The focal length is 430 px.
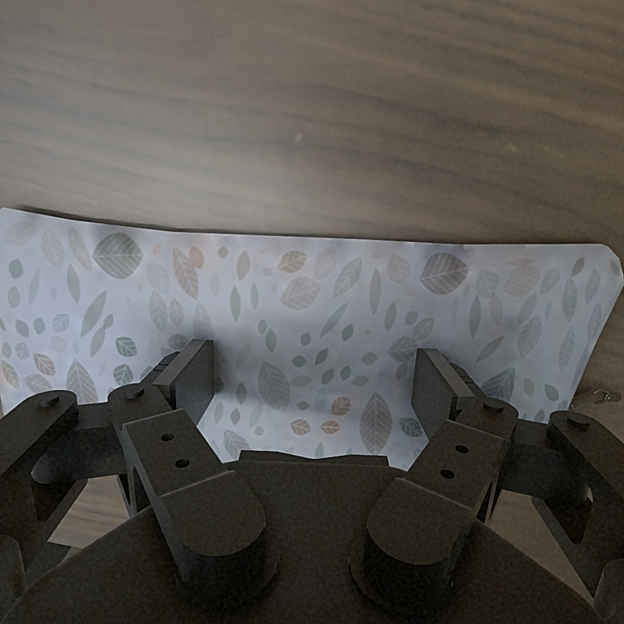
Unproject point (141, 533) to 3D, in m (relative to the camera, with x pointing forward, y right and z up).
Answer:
(0.068, -0.027, -0.035)

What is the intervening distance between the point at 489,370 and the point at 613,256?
0.180 ft

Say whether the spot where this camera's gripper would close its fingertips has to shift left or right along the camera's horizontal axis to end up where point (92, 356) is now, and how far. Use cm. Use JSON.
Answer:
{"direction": "left", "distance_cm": 7.8}

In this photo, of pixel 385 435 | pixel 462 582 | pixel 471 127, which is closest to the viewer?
pixel 462 582

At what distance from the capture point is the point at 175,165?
0.142m

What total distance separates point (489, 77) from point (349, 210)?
0.059 metres

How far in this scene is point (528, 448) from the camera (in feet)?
0.336

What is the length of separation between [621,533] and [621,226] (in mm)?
109

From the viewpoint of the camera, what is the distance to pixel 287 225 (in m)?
0.147

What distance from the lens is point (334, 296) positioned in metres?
0.143

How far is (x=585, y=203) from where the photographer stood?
5.68 inches

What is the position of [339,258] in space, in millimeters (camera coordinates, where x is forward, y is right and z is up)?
(141, 9, 18)

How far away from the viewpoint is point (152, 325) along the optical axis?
0.483 feet

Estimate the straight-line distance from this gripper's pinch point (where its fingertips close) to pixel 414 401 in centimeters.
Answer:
3.8

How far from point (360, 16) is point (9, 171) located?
0.123 metres

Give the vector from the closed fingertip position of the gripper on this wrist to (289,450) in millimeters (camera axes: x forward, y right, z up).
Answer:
(5, -9, -33)

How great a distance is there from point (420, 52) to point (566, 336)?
4.10 inches

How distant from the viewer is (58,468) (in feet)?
0.335

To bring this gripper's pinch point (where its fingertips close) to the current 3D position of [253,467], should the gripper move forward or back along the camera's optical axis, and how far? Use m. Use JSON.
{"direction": "back", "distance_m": 0.072}

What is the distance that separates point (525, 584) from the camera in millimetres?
62

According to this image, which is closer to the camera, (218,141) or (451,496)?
(451,496)

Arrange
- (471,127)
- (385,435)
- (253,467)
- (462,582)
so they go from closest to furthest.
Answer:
(462,582), (253,467), (471,127), (385,435)

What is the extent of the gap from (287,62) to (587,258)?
0.378 ft

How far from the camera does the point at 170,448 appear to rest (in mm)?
79

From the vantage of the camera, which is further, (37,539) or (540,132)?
(540,132)

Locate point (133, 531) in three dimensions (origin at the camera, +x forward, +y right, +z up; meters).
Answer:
(0.068, -0.028, -0.035)
